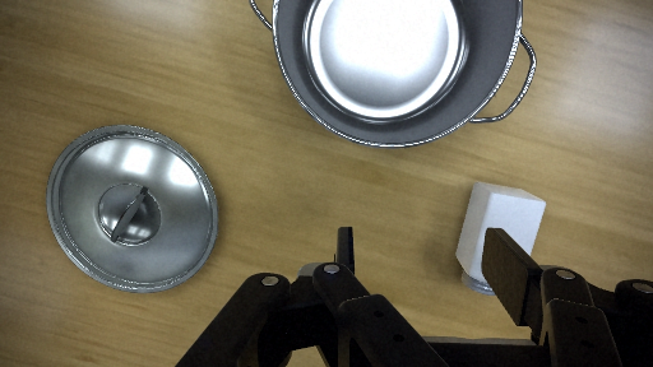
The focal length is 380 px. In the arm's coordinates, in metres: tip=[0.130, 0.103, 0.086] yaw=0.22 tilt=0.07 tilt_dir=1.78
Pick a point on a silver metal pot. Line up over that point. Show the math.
Silver metal pot: pixel (385, 60)
Going straight down, the gripper lands at: (389, 190)
Error right in the picture ~ -0.007 m
Error up in the picture ~ 0.085 m
Picture right, in the arm's axes = (cos(yaw), sin(yaw)) = (cos(0.22), sin(0.22)) = (0.976, 0.218)
Picture up, in the arm's axes = (-sin(yaw), cos(yaw)) = (-0.218, 0.976)
Move = error right * picture right + error up * picture up = -0.007 * (0.976, 0.218) + 0.085 * (-0.218, 0.976) = (-0.025, 0.081) m
New position = tip + move = (0.130, 0.103) + (-0.025, 0.081) = (0.105, 0.184) m
Length of the move = sqrt((-0.025)**2 + 0.081**2) = 0.085 m
Already lined up (within 0.02 m)? 0.085 >= 0.02, so no
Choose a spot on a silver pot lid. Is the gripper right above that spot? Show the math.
Silver pot lid: pixel (152, 187)
Going straight down, the gripper lands at: (389, 190)
Error right in the picture ~ -0.160 m
Error up in the picture ~ 0.002 m
Picture right, in the arm's axes = (cos(yaw), sin(yaw)) = (cos(0.22), sin(0.22)) = (0.976, 0.218)
Picture up, in the arm's axes = (-sin(yaw), cos(yaw)) = (-0.218, 0.976)
Move = error right * picture right + error up * picture up = -0.160 * (0.976, 0.218) + 0.002 * (-0.218, 0.976) = (-0.157, -0.033) m
New position = tip + move = (0.130, 0.103) + (-0.157, -0.033) = (-0.027, 0.070) m
Length of the move = sqrt((-0.157)**2 + (-0.033)**2) = 0.160 m
Lined up (within 0.02 m)? 0.160 >= 0.02, so no
